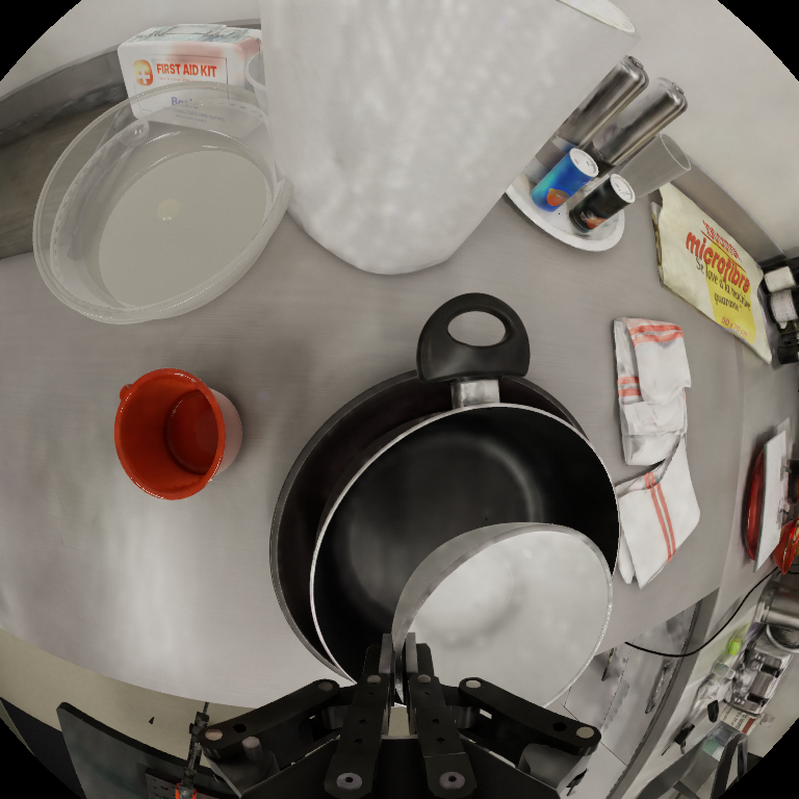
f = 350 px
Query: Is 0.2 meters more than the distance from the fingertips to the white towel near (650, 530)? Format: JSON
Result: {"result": false}
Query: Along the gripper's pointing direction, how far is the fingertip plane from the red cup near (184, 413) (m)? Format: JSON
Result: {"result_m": 0.115}
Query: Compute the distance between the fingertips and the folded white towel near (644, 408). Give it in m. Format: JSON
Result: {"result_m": 0.381}
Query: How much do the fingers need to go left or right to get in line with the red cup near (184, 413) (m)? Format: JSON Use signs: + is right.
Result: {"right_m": -0.193}
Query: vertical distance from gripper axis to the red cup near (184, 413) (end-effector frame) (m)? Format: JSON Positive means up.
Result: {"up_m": 0.126}
